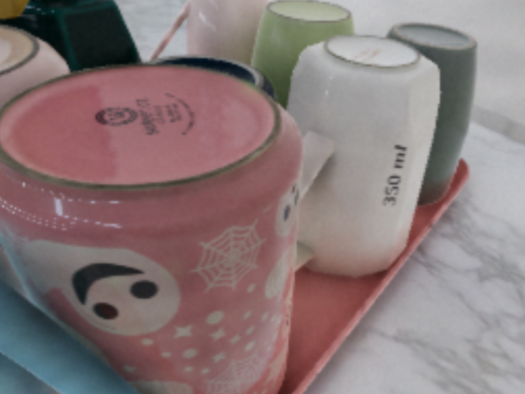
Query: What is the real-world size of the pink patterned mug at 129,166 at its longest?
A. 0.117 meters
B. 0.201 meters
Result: A. 0.117 meters
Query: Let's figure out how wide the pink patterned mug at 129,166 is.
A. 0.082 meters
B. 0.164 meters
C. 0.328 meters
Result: A. 0.082 meters
